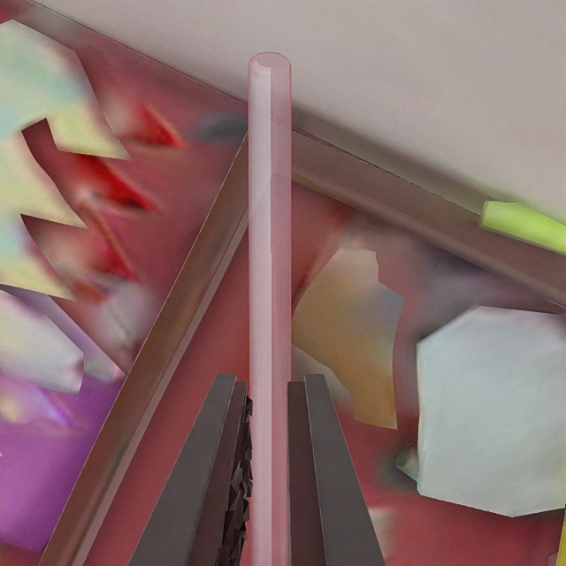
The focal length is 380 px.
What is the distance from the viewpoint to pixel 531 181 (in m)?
0.104

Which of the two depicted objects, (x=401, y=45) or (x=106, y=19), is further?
(x=106, y=19)

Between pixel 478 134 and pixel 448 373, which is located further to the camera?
pixel 448 373

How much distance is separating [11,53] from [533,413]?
236mm

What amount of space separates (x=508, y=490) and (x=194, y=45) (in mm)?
188

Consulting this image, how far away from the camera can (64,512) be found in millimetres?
128

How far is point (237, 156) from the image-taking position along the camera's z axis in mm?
124

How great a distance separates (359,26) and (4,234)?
5.34 inches

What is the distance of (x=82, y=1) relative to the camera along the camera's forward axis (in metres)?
0.126

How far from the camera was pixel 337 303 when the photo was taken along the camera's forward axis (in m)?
0.145

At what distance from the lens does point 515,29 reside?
0.198 feet

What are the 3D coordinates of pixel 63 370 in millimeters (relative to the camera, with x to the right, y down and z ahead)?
(-82, 33, 142)

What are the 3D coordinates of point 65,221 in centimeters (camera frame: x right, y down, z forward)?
(-7.8, -2.2, 13.7)

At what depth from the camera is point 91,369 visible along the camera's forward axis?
14.9 centimetres

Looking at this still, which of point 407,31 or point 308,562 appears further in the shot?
point 407,31

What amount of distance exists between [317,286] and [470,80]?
8.4 centimetres

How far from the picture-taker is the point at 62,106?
0.458 ft
